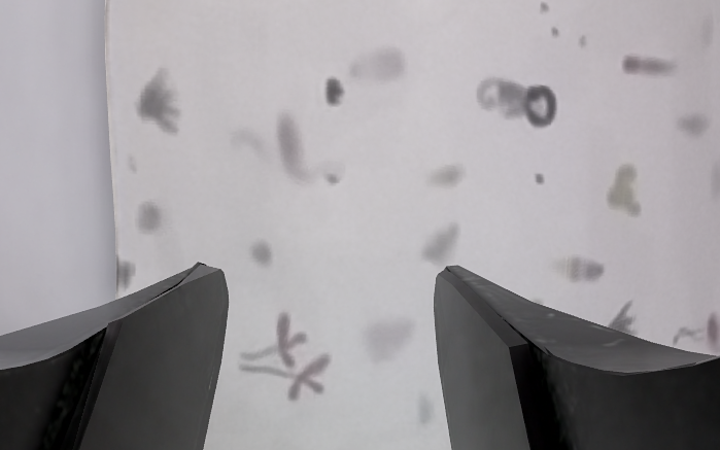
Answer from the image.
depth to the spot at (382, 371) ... 26.3 cm.
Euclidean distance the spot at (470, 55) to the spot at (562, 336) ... 21.1 cm.
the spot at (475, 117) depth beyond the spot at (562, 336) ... 19.7 cm.
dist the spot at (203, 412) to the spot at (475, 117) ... 19.0 cm.
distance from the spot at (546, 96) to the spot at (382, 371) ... 13.7 cm.
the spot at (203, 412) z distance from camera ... 11.2 cm.
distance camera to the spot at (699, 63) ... 28.8 cm.
